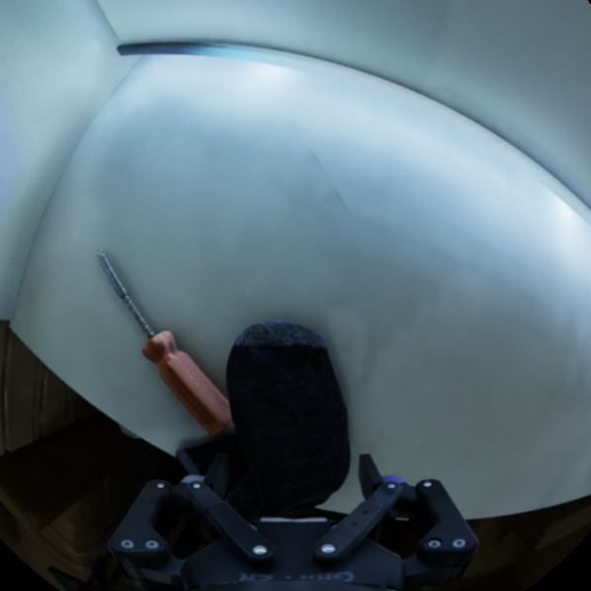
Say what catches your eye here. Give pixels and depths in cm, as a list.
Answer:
- orange screwdriver (177, 371): 18.5 cm

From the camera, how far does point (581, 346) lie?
213 mm

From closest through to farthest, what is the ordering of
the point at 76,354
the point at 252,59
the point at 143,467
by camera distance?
the point at 252,59, the point at 76,354, the point at 143,467

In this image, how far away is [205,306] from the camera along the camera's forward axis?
0.216 metres

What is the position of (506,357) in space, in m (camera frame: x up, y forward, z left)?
(-0.067, 0.213, -0.209)

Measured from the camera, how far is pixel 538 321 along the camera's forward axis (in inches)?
8.46

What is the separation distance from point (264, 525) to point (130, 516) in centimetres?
5.9

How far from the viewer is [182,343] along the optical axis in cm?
21.4

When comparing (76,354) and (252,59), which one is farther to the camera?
(76,354)

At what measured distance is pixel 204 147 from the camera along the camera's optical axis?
22.3cm

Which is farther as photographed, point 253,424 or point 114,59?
point 114,59

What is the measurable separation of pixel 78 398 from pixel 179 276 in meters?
0.814

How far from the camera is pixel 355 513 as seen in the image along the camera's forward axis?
3.61 inches

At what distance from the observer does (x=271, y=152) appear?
0.730ft

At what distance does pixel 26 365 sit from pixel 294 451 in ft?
2.225

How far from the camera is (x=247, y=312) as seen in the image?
0.216 meters

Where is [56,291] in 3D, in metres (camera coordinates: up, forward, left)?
(-0.003, 0.216, 0.256)

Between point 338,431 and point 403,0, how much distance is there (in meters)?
0.300
